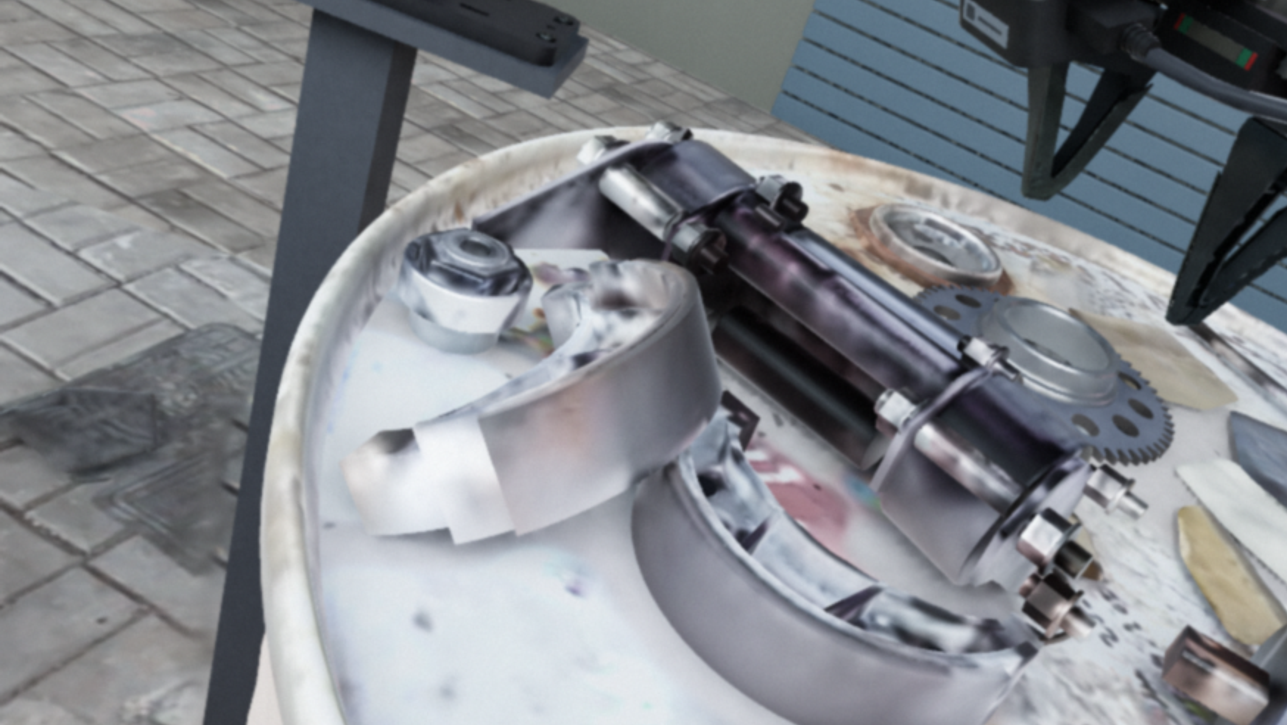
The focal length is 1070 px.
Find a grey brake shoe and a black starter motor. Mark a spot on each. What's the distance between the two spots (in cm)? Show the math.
Grey brake shoe: at (514, 450), depth ~ 22.5 cm
Black starter motor: at (944, 454), depth ~ 27.3 cm
Offset across the image ~ 10.0 cm
Depth offset = 27.3 - 22.5 = 4.8 cm
Total distance = sqrt(offset across the image**2 + depth offset**2) = sqrt(10.0**2 + 4.8**2) = 11.1 cm
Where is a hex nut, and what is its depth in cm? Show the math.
Location: (457, 267)
Edges: (400, 271), (524, 312)
Apparent size = sqrt((524 - 400)**2 + (312 - 271)**2) = 131 px
Physical size ~ 3.5 cm
Depth = focal length * physical size / apparent size = 1070 * 3.5 / 131 = 28.6 cm
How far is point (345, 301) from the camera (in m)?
0.285
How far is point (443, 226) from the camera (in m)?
0.359
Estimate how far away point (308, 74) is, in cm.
54.8
